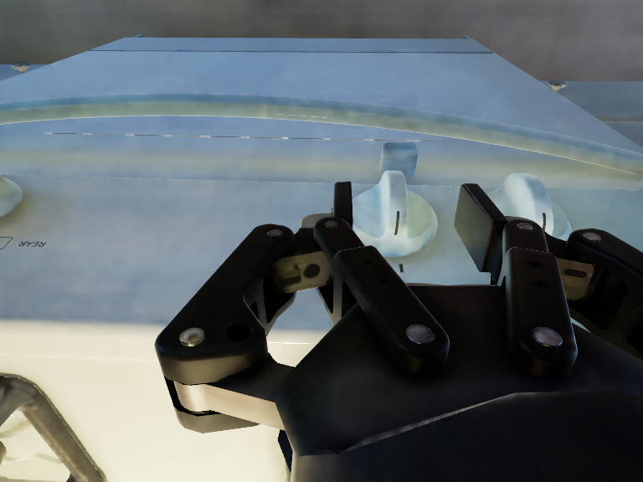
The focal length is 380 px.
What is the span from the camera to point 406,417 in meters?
0.069

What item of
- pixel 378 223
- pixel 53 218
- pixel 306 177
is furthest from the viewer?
pixel 306 177

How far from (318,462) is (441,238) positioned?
18.6 centimetres

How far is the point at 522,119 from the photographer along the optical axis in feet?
1.297

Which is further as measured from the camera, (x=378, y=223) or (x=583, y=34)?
(x=583, y=34)

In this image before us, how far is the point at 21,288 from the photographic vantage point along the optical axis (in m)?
0.200

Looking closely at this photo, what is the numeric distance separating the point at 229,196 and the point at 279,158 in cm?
7.9

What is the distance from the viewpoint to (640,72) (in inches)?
36.78

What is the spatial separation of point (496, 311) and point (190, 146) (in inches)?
12.03

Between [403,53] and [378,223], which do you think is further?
[403,53]

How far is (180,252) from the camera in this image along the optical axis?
0.217 meters

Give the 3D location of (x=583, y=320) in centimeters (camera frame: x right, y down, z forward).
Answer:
(8.3, 2.5, 12.2)

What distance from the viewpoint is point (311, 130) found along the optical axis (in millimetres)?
369

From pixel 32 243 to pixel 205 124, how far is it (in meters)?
0.204

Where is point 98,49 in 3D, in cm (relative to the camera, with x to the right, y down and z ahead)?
(-40.7, -34.9, 70.0)

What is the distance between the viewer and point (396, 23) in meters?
0.901

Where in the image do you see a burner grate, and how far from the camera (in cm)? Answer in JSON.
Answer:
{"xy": [27, 403], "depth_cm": 21.9}

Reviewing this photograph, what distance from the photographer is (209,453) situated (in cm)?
26.3
